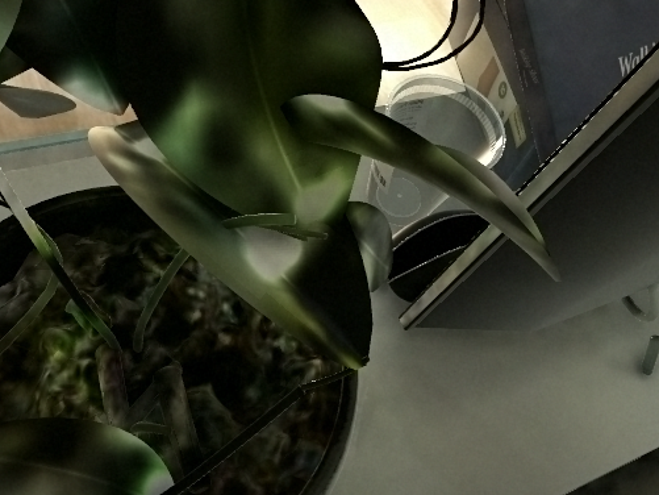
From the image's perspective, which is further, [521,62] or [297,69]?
[521,62]

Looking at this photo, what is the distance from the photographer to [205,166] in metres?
0.215

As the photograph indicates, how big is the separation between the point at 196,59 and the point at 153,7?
0.072 feet

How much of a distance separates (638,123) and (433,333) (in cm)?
34.9

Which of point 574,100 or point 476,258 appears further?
point 574,100

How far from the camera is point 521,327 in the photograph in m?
0.547

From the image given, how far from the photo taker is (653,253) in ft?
1.331

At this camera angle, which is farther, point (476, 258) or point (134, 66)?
point (476, 258)

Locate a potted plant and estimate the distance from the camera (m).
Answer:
(203, 444), 0.304 m

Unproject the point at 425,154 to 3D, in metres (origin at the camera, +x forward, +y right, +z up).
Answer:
(0.178, 0.029, 0.028)

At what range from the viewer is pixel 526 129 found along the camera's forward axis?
2.057ft

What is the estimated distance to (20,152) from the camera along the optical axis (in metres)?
0.856

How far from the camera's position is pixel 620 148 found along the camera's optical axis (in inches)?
11.81

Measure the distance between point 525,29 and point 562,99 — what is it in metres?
0.083

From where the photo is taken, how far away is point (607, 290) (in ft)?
1.577

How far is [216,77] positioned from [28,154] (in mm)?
770

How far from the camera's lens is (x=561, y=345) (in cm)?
62.0

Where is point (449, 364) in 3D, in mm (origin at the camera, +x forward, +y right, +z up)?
(585, 116, -112)
